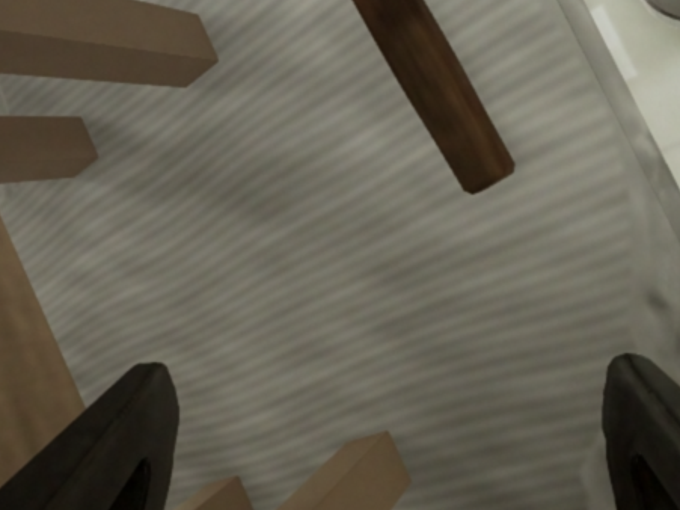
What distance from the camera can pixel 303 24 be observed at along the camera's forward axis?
1.271 ft

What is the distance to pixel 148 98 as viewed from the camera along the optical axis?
1.546 ft

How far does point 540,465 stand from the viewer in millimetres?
363

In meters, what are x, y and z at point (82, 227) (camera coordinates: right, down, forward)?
(-0.229, -0.026, 0.541)

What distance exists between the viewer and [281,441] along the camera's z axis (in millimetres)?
469

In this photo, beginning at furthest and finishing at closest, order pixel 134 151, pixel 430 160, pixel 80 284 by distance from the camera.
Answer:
pixel 80 284
pixel 134 151
pixel 430 160

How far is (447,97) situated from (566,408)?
197 millimetres

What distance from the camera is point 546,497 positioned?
0.36m

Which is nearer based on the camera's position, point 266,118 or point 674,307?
point 674,307

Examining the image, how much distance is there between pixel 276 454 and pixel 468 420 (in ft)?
0.55

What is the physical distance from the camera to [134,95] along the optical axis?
0.48 metres

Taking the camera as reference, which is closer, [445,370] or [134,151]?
[445,370]

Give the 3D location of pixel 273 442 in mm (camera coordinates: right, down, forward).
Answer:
(-50, 147, 474)

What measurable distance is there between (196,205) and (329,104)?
14.4cm

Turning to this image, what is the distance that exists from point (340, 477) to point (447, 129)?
0.22 metres

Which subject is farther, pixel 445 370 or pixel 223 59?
pixel 223 59

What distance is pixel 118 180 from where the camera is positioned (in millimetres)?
506

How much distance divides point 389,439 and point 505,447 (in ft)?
0.27

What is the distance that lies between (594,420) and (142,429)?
315 millimetres

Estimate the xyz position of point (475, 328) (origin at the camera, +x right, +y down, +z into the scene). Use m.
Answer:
(0.086, 0.046, 0.367)

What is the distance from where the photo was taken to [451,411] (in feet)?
1.27

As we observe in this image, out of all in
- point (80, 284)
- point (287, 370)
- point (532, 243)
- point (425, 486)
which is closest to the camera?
point (532, 243)

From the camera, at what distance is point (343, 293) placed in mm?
413
